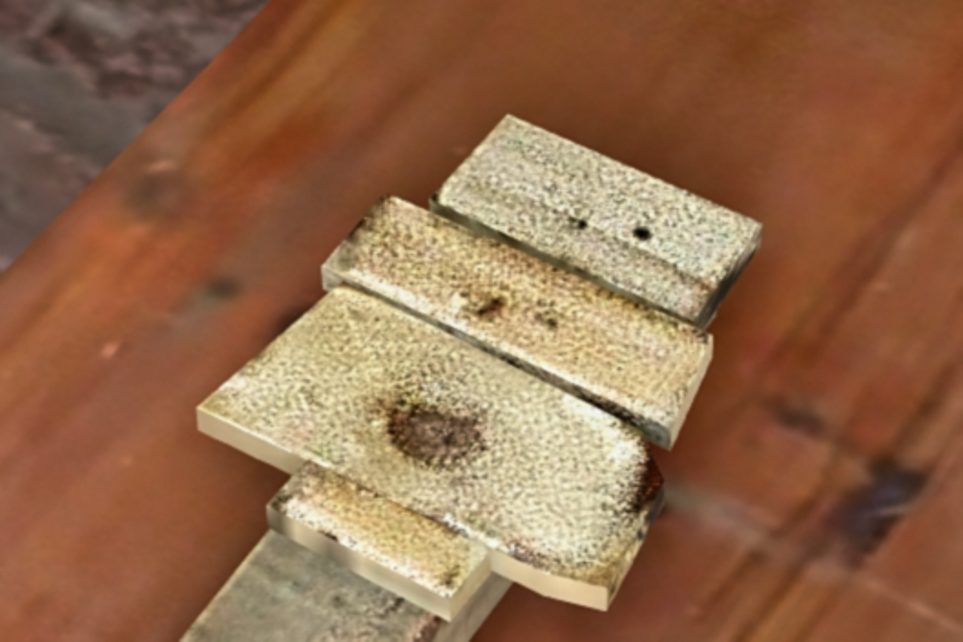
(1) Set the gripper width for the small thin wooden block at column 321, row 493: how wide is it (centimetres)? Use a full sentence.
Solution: The real width of the small thin wooden block at column 321, row 493 is roughly 1.8 cm.
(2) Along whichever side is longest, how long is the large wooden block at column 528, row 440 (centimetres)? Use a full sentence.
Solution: In the real world, the longest dimension of the large wooden block at column 528, row 440 is about 10.2 cm.
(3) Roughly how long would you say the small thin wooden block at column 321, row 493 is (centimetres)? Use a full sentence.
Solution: The object referred to as the small thin wooden block at column 321, row 493 is roughly 5.0 cm long.
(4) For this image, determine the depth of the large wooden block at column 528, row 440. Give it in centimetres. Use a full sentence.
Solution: The range from the camera to the large wooden block at column 528, row 440 is 103.5 cm.
